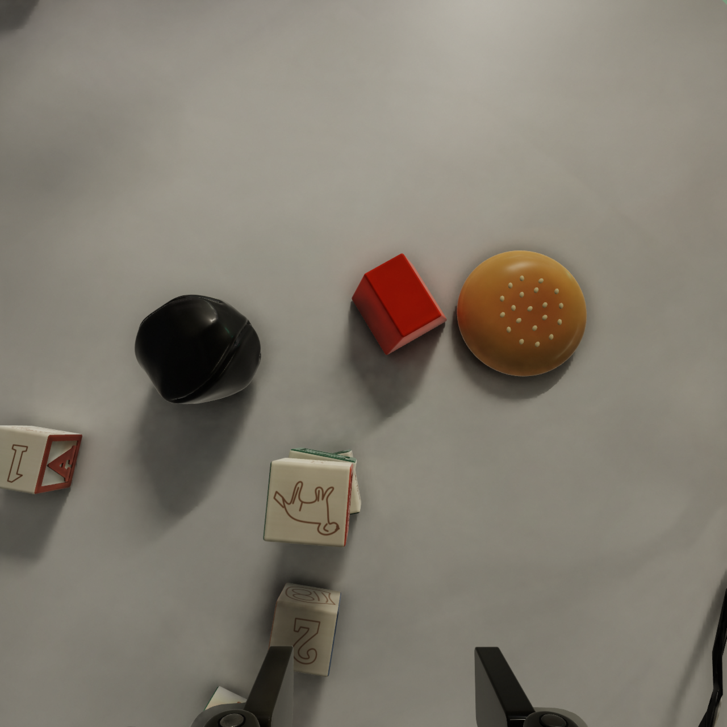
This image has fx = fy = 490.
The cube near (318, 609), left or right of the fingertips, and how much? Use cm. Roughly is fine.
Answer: 3 cm left
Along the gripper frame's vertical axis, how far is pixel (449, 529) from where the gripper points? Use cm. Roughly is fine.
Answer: 2 cm up
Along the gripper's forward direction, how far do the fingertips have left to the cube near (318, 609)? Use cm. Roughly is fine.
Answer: 9 cm
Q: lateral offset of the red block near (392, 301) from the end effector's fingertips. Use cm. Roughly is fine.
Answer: 1 cm right
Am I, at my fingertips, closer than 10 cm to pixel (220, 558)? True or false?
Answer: false
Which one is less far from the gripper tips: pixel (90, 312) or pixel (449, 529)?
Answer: pixel (449, 529)
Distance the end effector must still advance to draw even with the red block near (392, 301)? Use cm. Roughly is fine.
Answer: 9 cm
